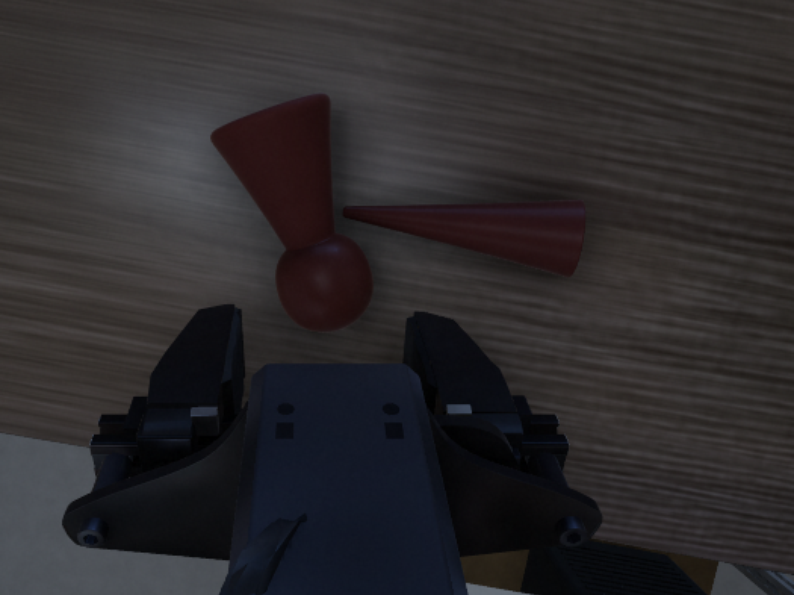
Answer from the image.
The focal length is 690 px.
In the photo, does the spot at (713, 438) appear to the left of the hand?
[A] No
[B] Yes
A
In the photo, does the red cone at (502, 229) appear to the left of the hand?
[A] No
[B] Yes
A
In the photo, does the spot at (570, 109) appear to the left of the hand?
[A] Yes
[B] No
B
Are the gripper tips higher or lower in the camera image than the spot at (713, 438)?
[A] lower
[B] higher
B
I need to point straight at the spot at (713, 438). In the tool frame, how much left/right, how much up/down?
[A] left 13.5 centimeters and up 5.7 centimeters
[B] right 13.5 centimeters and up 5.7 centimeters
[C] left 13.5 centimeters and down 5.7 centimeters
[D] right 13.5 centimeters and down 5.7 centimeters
D
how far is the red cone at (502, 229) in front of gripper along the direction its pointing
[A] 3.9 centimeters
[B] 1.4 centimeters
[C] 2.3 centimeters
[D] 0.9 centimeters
A
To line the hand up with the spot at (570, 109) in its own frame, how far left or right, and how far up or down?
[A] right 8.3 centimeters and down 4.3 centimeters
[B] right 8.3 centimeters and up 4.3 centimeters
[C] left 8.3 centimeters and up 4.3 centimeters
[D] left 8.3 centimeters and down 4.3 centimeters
B
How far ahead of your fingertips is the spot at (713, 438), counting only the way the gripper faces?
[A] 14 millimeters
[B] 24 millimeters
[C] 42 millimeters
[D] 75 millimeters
B
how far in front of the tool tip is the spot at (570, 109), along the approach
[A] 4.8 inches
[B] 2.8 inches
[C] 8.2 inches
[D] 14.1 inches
B
